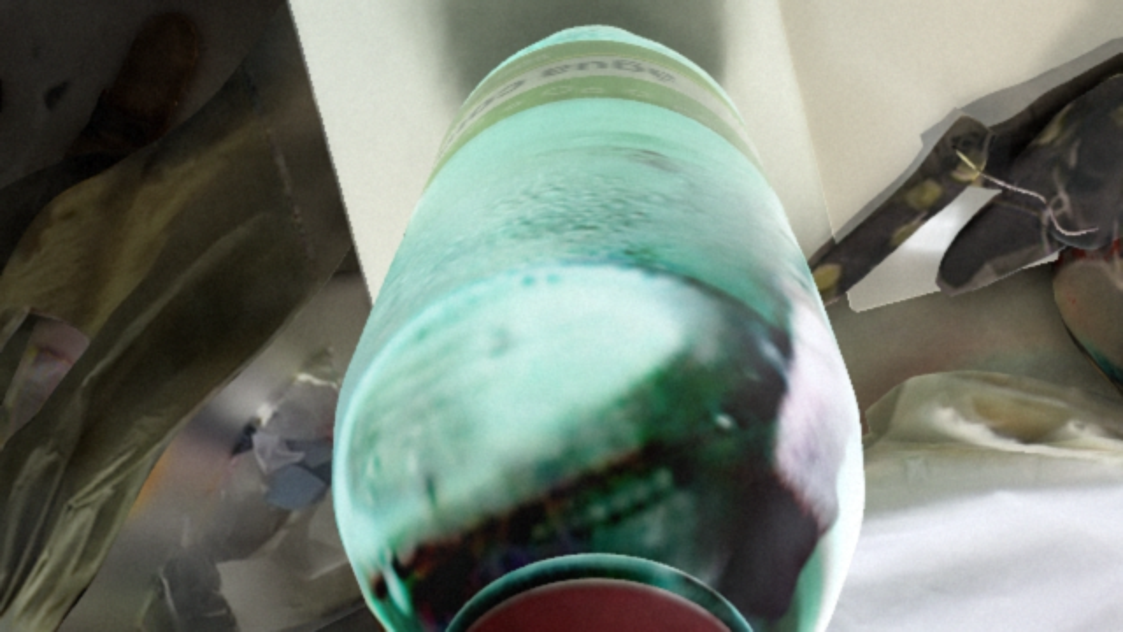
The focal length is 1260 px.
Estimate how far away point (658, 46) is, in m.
0.250
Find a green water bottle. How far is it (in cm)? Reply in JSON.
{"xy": [534, 445], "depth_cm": 12.3}
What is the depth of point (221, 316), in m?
0.569
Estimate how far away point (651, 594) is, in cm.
11.1
